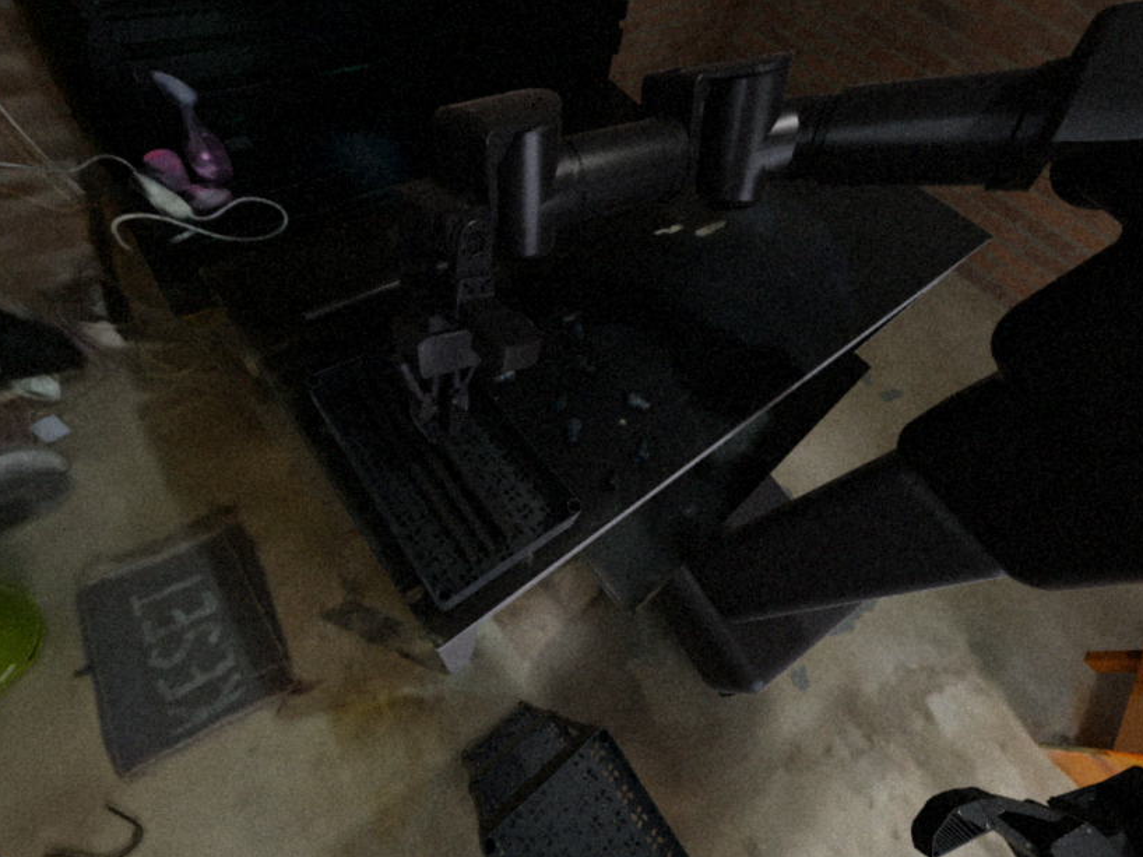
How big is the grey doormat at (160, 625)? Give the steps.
True size ≈ 44.7 cm
Endpoints: (131, 564), (209, 729)
Size in the image = √((209 - 131)² + (729 - 564)²) = 183 px
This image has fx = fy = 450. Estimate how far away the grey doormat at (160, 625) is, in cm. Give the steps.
Depth = focal length · true size / size in the image = 450 · 44.7 / 183 = 109.9 cm
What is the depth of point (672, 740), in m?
1.136
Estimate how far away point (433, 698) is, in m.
1.092
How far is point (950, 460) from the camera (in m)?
0.511
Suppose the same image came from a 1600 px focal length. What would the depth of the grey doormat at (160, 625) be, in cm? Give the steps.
Depth = focal length · true size / size in the image = 1600 · 44.7 / 183 = 390.8 cm
